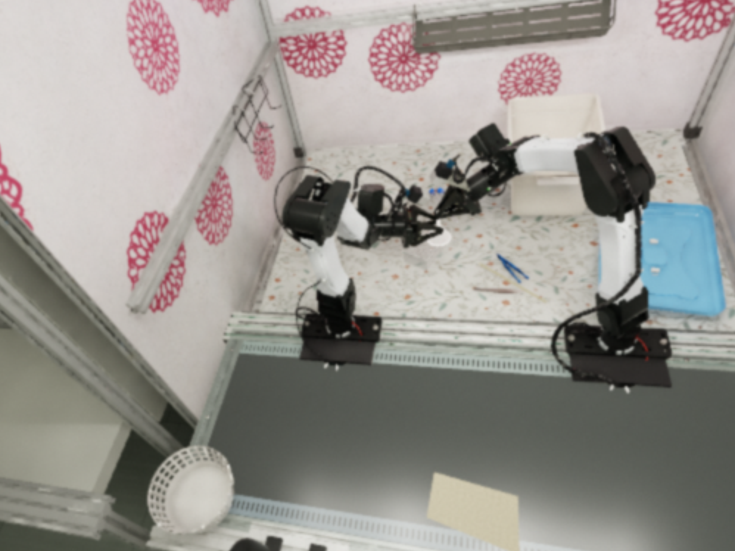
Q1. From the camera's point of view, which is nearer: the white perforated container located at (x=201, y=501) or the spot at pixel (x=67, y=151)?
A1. spot at pixel (x=67, y=151)

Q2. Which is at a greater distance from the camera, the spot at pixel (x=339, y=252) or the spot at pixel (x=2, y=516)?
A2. spot at pixel (x=339, y=252)

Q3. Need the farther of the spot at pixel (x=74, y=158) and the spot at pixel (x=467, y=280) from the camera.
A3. spot at pixel (x=467, y=280)

